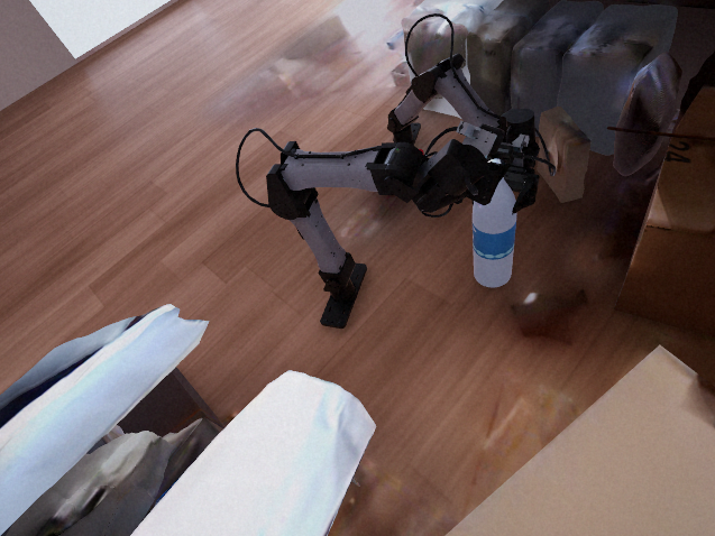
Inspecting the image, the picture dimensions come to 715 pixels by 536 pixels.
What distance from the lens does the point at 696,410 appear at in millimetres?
516

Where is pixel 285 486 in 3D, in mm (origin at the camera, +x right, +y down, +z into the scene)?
(-98, 299, 595)

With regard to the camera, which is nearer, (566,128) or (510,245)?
(510,245)

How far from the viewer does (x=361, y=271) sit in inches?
46.46

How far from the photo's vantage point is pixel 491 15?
1275mm

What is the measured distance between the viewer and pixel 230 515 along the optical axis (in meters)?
0.58

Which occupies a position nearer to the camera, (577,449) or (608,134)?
(577,449)

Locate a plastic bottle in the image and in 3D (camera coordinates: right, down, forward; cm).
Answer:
[492, 220], at (27.5, -9.8, 88.6)

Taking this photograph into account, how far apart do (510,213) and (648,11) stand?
72.0cm

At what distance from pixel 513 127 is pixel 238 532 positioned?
877 millimetres

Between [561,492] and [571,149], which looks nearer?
[561,492]

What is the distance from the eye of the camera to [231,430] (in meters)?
0.68

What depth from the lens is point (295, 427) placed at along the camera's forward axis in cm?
65.4

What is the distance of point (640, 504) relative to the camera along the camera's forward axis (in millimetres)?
476

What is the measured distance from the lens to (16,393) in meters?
0.79

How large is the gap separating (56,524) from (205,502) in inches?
10.29

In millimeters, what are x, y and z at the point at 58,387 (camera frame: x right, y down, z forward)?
(-530, 212, 771)

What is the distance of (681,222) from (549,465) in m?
0.48
